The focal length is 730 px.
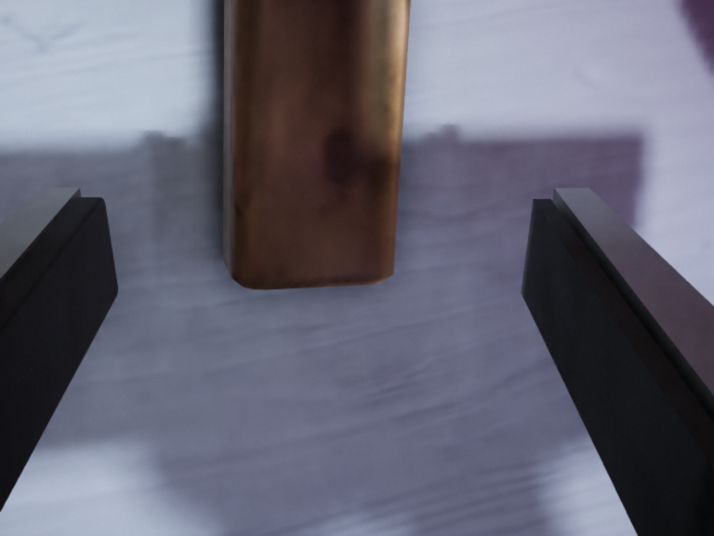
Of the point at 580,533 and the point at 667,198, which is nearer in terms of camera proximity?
the point at 667,198

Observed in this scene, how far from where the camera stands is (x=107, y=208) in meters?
0.141

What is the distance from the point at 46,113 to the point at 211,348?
56 millimetres

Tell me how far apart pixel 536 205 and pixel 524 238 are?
9.1 cm

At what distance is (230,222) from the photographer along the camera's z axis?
0.132 metres

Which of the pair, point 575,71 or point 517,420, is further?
point 517,420

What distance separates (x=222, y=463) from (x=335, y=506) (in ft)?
0.099

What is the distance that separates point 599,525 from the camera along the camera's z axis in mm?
200

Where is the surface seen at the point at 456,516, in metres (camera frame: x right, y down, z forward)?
(0.025, 0.063, 0.185)

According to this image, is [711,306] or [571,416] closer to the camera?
[711,306]

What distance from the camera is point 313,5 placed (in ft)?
0.392

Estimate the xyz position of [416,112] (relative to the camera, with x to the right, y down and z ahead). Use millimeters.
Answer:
(13, -33, 154)

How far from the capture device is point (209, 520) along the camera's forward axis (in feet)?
0.542

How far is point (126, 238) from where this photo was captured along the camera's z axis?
143mm

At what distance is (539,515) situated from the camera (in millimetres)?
193

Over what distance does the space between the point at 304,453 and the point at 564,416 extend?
0.068 metres

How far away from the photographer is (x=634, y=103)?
0.168 meters

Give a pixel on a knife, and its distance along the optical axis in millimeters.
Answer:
(291, 210), 127 millimeters
